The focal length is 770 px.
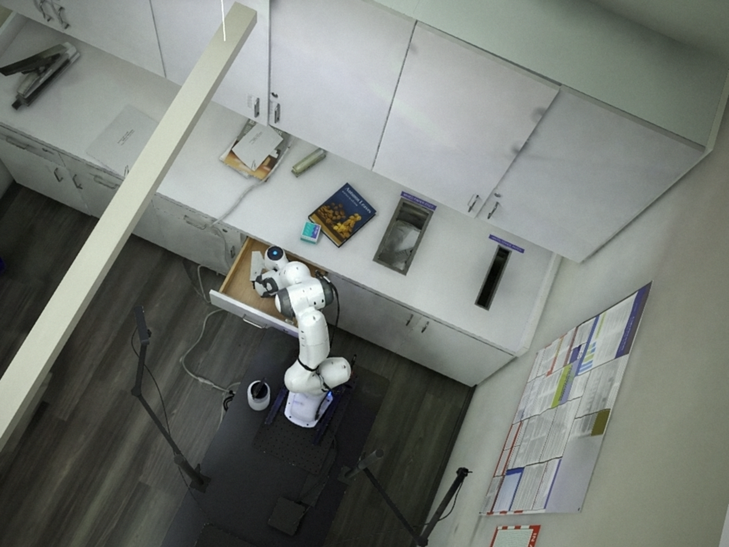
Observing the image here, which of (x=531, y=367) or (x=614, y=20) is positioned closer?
(x=614, y=20)

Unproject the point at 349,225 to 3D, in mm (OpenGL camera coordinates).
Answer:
(-68, 213, -3400)

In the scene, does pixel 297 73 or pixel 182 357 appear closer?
pixel 297 73

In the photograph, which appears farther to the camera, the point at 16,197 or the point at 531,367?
the point at 16,197

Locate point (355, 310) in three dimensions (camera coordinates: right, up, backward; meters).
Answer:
(-0.043, -0.178, -3.713)

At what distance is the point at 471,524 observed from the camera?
2928 millimetres

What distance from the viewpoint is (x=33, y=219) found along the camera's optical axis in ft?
13.685

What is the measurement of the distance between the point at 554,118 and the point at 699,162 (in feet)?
1.418

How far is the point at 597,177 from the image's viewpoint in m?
2.454

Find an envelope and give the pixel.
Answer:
[258,142]

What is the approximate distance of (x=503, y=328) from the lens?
3.377m

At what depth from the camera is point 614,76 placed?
2.196 meters

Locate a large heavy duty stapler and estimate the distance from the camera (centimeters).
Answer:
[58, 56], 344.5 centimeters

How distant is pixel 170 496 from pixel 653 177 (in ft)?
8.946

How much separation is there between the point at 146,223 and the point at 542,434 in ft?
7.499

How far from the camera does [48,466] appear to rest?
3766mm

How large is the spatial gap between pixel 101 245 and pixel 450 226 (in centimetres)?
198.4

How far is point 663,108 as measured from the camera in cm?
218.0

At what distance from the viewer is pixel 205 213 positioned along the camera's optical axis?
337.9cm
